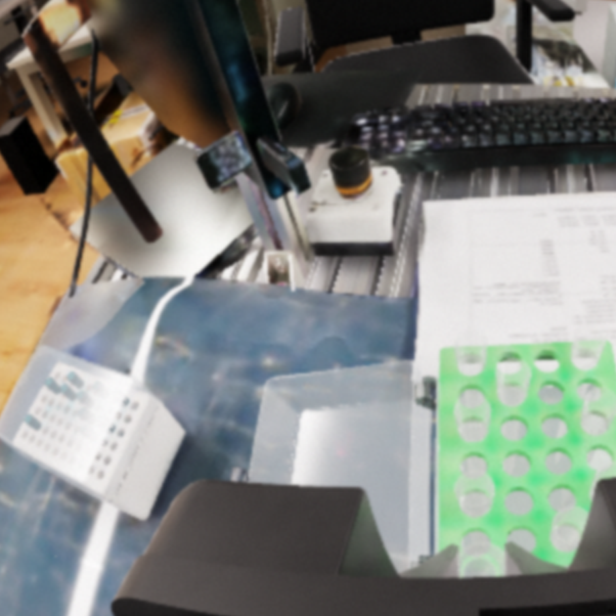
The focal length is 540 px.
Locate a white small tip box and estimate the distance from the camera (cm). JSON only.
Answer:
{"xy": [96, 440], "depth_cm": 33.9}

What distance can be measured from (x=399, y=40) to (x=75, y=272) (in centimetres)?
111.8

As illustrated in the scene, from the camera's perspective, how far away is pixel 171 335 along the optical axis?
1.559 ft

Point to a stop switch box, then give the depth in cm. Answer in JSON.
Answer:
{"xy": [352, 190], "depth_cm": 45.1}

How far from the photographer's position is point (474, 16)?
1230 mm

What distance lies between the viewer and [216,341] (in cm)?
45.9

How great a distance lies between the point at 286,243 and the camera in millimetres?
461

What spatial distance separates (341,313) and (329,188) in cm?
11.9

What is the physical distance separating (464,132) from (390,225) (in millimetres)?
164

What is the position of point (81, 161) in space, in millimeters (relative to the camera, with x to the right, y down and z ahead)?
(-786, -468, 1678)

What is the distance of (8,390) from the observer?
1613 mm

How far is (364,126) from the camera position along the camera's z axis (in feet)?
1.99

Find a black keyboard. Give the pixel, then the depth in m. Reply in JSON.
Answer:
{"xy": [482, 135], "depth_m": 0.517}

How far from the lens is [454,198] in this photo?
1.675ft

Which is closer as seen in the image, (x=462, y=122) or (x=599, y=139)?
(x=599, y=139)

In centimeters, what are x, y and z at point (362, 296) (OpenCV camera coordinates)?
(4.7, -1.0, 45.8)

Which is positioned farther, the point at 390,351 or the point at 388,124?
the point at 388,124

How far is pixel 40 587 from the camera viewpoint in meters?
0.37

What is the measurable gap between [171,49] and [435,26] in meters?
1.24

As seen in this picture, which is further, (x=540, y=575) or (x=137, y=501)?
(x=137, y=501)
